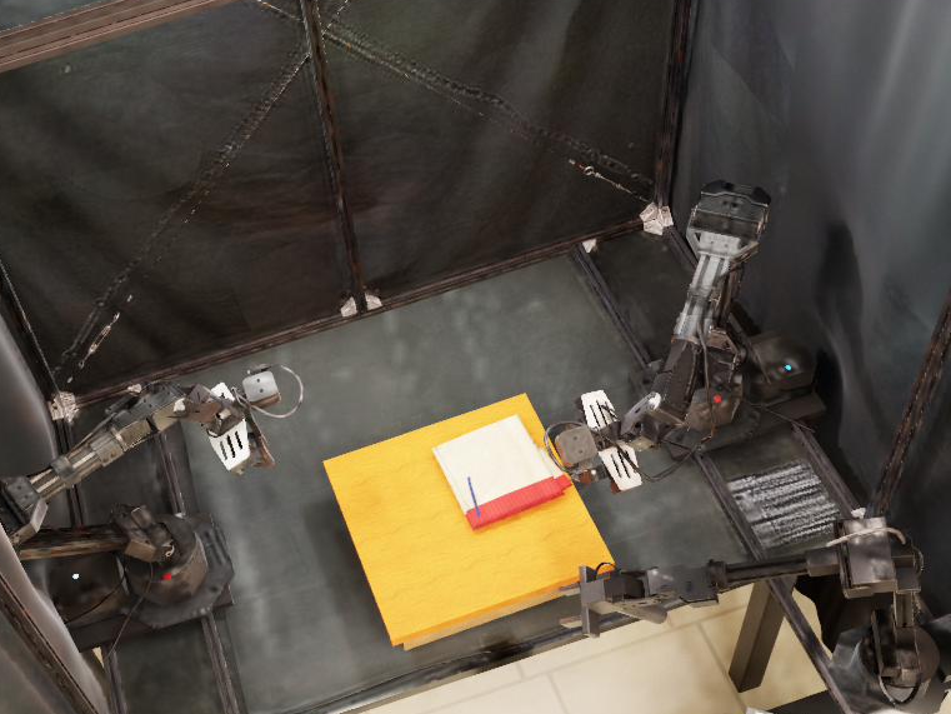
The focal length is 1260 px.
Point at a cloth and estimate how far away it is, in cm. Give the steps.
Position in the image: (504, 463)
Edges: (453, 490), (545, 451)
Apparent span = √((545 − 453)² + (490 − 451)²) = 100 px
Real span ≈ 16.6 cm
Depth = focal length × real span / apparent span = 1260 × 16.6 / 100 = 209.2 cm
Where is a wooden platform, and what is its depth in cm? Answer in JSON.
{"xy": [405, 510], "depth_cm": 202.8}
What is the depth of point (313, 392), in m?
2.312
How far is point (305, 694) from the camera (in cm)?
196.8
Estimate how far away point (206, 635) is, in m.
2.032
